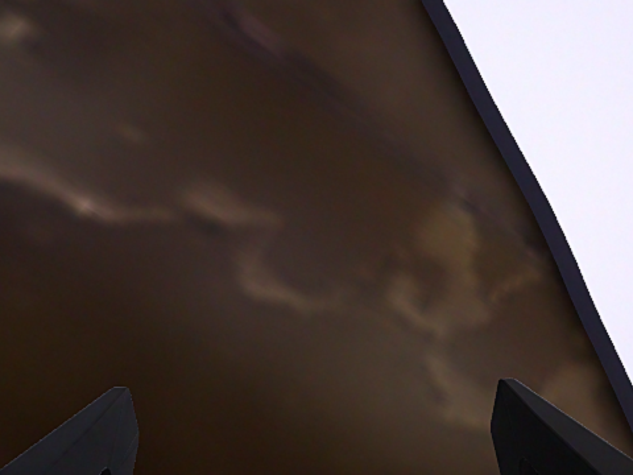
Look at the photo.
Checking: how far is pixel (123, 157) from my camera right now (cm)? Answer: Somewhere near 17.9 centimeters.
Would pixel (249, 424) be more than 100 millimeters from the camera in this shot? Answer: yes
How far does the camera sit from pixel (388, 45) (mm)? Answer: Depth: 217 millimeters.
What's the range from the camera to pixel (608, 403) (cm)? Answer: 22.7 centimeters.
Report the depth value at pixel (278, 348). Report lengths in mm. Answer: The camera is 186 millimeters from pixel (278, 348).
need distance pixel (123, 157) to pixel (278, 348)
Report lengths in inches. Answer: Around 3.2 inches, point to point.
